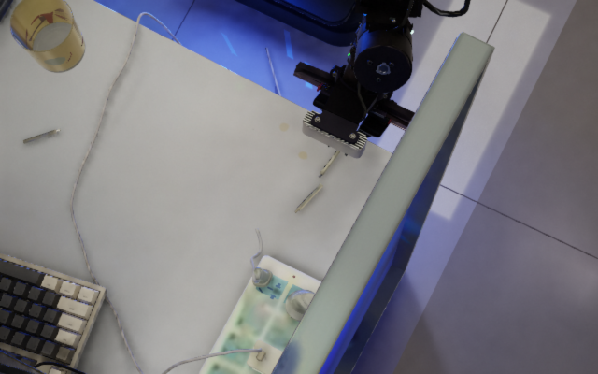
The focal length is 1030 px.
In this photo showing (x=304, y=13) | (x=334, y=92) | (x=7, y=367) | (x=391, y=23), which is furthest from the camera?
(x=304, y=13)

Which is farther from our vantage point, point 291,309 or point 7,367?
point 291,309

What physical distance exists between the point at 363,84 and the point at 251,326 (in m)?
0.326

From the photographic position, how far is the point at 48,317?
49.11 inches

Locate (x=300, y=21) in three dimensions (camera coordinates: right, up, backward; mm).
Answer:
(3, 332, -2068)

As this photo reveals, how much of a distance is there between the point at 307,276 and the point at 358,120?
0.681 feet

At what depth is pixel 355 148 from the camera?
1179 mm

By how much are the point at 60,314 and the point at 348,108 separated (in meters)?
0.431

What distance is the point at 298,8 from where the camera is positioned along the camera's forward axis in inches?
79.60

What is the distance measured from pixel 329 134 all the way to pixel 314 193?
5.81 inches

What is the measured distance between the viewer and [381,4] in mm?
1150

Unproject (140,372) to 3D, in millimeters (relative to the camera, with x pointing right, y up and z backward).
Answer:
(-190, -222, -1236)

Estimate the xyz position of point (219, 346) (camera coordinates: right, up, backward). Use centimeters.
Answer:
(-9.6, -19.1, -123.9)

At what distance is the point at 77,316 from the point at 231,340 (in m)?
0.194

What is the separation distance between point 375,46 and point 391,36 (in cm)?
2.5

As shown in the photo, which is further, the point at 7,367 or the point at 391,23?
the point at 391,23

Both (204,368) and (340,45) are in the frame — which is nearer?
(204,368)

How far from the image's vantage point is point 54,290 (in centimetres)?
126.2

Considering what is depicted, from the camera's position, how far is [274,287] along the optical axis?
1255 millimetres

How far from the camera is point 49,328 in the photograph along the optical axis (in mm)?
1242

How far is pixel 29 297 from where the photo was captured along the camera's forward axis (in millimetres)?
1255

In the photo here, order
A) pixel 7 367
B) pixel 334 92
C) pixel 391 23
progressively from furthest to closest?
pixel 334 92, pixel 391 23, pixel 7 367

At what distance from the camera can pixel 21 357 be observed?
4.058ft
